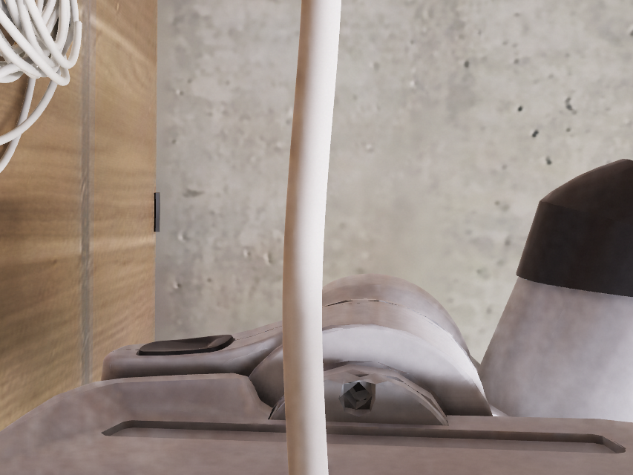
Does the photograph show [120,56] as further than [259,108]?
No

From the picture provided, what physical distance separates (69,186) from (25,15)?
21.3 centimetres

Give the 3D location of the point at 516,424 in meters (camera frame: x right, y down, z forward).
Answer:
(0.058, 0.054, 0.251)

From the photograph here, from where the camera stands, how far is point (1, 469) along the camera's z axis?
21.0 cm

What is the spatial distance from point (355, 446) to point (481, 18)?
68.5 centimetres

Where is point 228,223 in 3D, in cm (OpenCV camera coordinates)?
(-8.9, -1.4, 86.0)

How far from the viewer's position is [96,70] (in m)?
0.658

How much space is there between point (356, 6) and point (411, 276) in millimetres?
272

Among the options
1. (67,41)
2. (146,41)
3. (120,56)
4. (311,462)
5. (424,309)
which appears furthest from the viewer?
(146,41)

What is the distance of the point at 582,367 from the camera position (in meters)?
0.316

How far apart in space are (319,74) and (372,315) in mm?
208

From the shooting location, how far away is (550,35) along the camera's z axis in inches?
33.06

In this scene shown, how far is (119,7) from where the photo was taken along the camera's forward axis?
0.720 metres

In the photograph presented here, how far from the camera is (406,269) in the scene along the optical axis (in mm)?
852

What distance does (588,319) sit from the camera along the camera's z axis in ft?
1.039

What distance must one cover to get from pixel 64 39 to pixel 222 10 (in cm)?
39.8

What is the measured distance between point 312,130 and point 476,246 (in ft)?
2.578

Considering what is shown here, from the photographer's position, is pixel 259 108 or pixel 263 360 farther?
pixel 259 108

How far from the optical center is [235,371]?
0.900ft

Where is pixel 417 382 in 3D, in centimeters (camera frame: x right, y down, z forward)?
(3.1, 4.5, 26.5)

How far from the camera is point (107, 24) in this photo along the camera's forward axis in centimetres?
68.5

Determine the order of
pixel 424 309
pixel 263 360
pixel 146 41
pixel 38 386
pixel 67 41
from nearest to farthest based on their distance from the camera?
pixel 263 360, pixel 424 309, pixel 67 41, pixel 38 386, pixel 146 41

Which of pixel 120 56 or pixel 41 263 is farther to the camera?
pixel 120 56
